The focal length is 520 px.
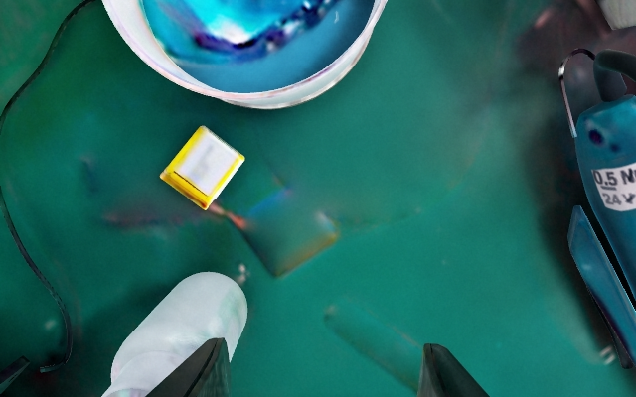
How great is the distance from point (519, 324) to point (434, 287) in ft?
0.133

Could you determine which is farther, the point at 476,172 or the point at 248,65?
the point at 476,172

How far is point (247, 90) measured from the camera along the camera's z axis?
0.179 meters

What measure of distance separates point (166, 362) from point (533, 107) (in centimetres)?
17.0

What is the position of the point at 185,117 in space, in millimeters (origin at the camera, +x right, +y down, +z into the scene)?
(-55, -34, 215)

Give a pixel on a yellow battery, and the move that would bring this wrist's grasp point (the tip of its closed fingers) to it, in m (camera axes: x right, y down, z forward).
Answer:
(200,171), offset (-0.048, -0.044, 0.113)

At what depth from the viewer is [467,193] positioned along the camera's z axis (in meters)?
0.219

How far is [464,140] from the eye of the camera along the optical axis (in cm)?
21.6

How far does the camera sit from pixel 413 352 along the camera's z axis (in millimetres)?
228

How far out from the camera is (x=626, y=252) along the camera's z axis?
0.197 metres

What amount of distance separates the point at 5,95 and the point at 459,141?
7.42 inches

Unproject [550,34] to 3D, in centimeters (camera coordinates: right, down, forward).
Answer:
(9.4, -6.6, 21.0)

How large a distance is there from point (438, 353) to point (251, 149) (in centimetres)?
14.2

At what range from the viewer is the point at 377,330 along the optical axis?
0.227 meters

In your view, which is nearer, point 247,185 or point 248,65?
point 248,65

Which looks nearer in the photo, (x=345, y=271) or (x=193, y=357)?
(x=193, y=357)

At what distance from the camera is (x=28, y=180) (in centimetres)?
21.9

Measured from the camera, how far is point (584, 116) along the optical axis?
0.194 m
